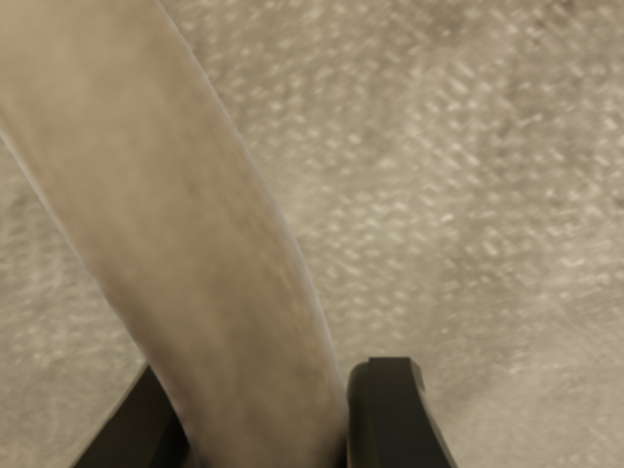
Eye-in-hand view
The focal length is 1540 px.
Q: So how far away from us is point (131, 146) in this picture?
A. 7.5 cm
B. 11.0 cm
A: B
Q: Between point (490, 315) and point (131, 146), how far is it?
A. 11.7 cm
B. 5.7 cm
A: A
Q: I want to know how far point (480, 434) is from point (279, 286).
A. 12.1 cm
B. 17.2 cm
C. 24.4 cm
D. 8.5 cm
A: A
